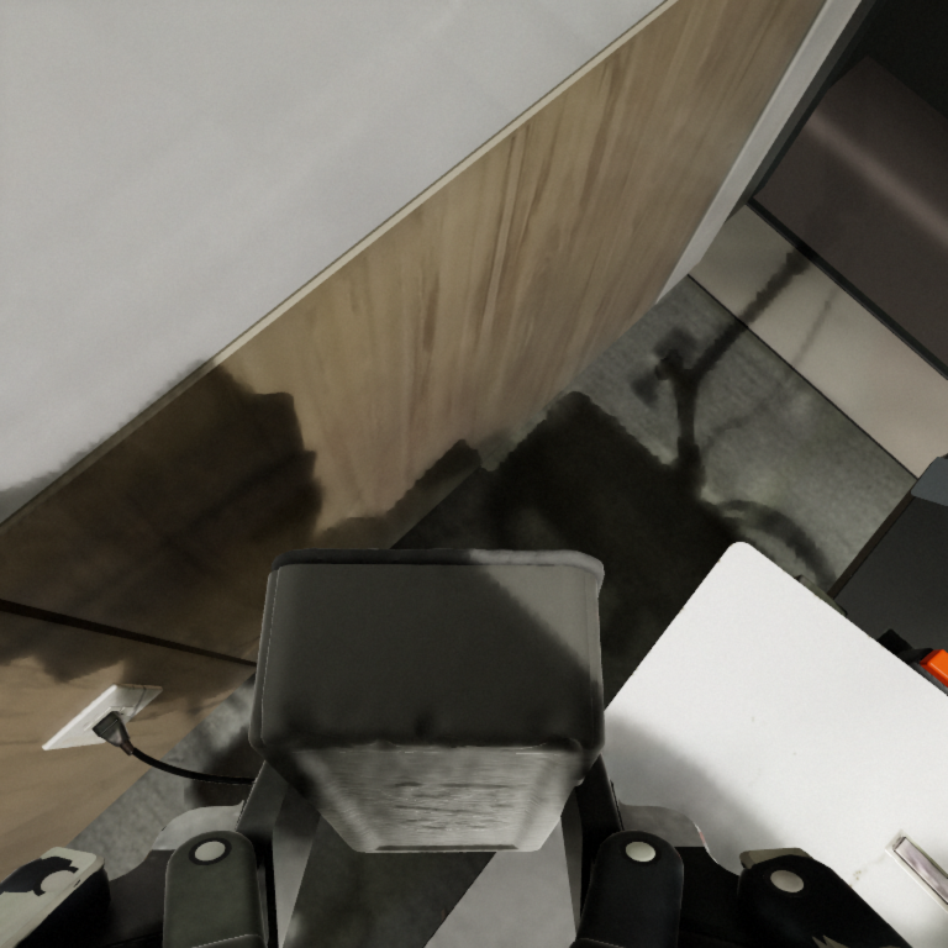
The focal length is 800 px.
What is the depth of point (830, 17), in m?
0.902
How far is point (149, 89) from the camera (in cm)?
28.4
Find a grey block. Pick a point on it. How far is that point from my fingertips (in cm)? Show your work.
Where the fingertips would meet: at (441, 753), depth ≈ 16.1 cm
Grey block: at (432, 716), depth ≈ 10.8 cm
Forward = object depth − fingertip depth = 10.8 − 16.1 = -5.3 cm
Right of the fingertips ≈ 0.1 cm
Down from the fingertips ≈ -2.3 cm
Total distance = √(forward² + right² + down²) = √((-5.3)² + 0.1² + (-2.3)²) = 5.8 cm
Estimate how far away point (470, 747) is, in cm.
10.8
